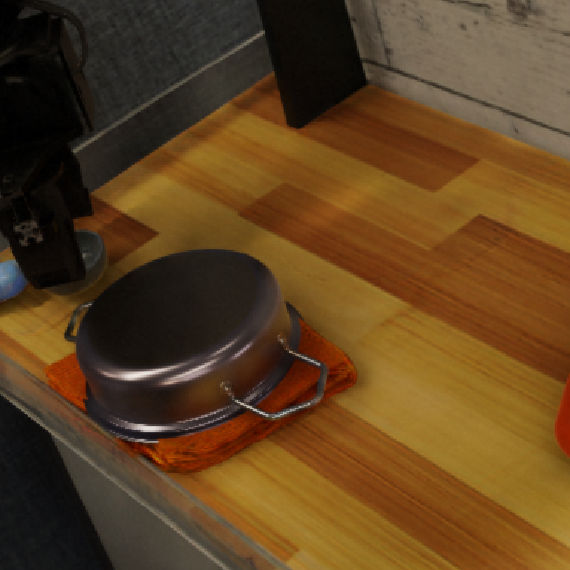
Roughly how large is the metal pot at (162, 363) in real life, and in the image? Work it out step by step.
True size ≈ 9.5 cm
Edge pixels: (85, 377), (300, 314)
Size in the image = √((300 - 85)² + (377 - 314)²) = 224 px
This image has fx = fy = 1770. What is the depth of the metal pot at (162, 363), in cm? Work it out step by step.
Distance = focal length · true size / size in the image = 1770 · 9.5 / 224 = 75.1 cm
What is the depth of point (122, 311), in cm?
73.4
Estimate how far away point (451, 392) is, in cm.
68.6
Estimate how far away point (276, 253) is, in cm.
79.8
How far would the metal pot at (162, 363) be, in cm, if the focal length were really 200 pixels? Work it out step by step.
Distance = focal length · true size / size in the image = 200 · 9.5 / 224 = 8.5 cm
